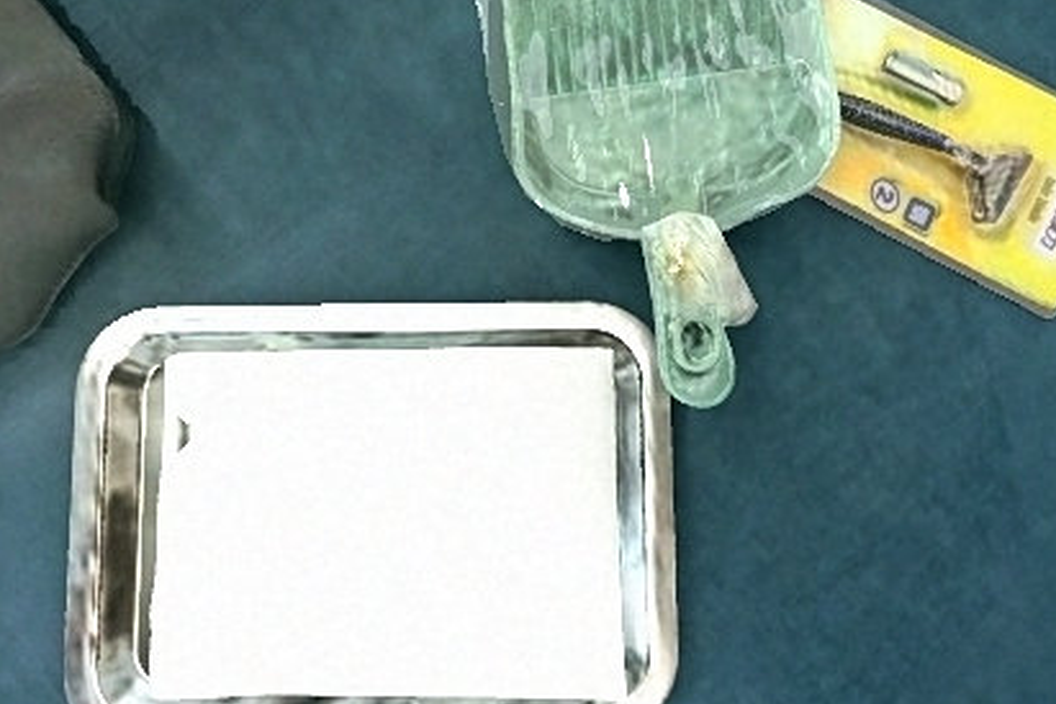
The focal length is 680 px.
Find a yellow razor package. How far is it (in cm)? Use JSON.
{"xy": [993, 158], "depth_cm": 31.6}
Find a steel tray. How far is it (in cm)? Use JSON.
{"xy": [127, 563], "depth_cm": 29.9}
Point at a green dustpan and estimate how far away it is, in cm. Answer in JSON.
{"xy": [687, 70], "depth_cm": 29.5}
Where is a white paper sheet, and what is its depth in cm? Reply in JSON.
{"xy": [273, 489], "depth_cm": 30.5}
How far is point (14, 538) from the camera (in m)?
0.30
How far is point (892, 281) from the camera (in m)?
0.32
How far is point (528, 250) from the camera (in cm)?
32.1
